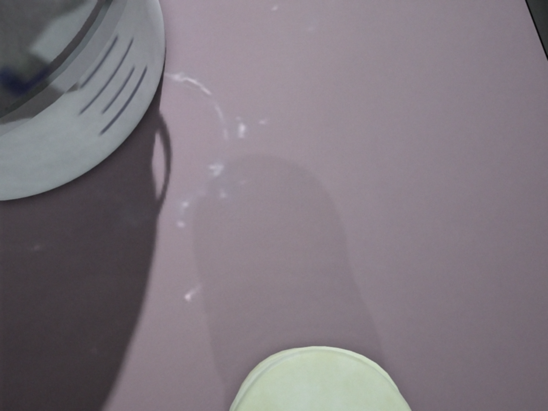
Q1. What's the depth to pixel 139,354 in mm? Just the number.
A1. 203

Q2. Tell me how far it is between pixel 349,34 and pixel 286,222. I need it in mm. Just the number.
A2. 114

Q3. From the viewpoint of this shot, is pixel 390,174 under 100 mm away? Return a boolean.
A3. False

Q4. How far from the camera would you say pixel 111,323 is in mm? Just the number.
A4. 207

Q5. How far does pixel 349,34 lie from the point of view of this shot in mm? Just the number.
A5. 240

Q6. Please report the distance between the lens and pixel 421,132. I need it in mm. Just the number.
A6. 226

